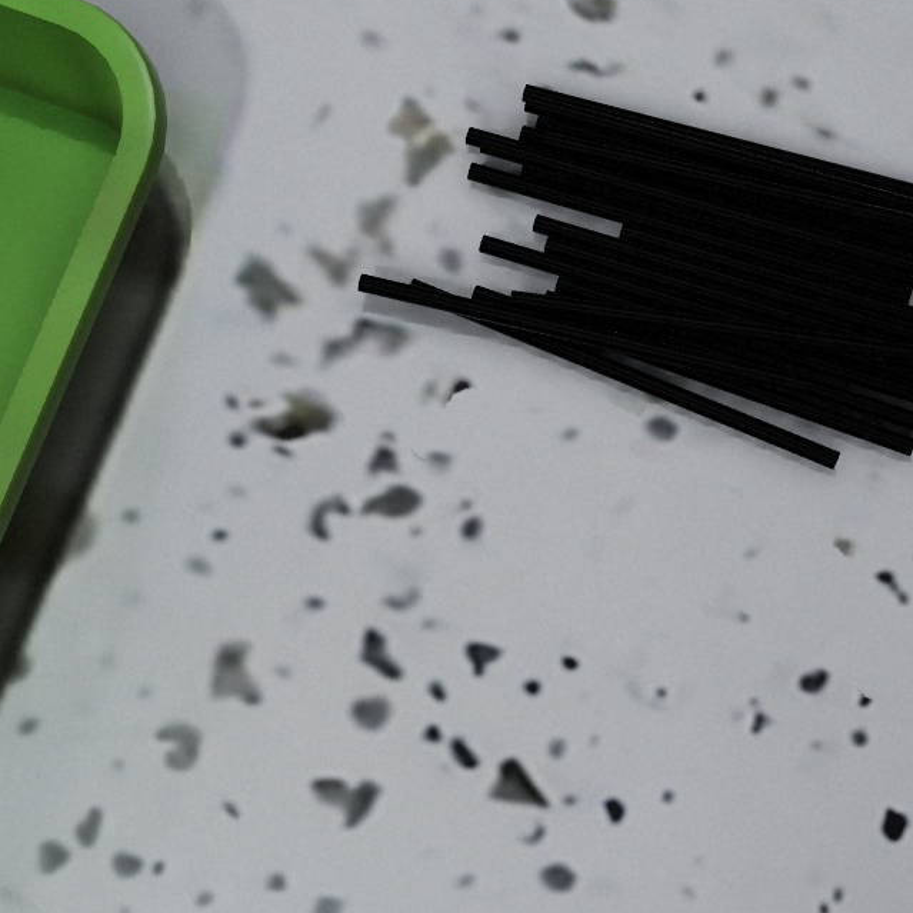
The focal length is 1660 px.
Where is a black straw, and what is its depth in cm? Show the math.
Pixel: (590, 333)
Endpoints: (358, 282), (810, 386)
Apparent span = √((810 - 358)² + (386 - 282)²) = 464 px
Real span ≈ 11.9 cm
Depth = focal length × real span / apparent span = 1660 × 11.9 / 464 = 42.6 cm
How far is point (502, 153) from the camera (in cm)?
43.6
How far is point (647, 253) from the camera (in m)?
0.431
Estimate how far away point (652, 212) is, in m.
0.434
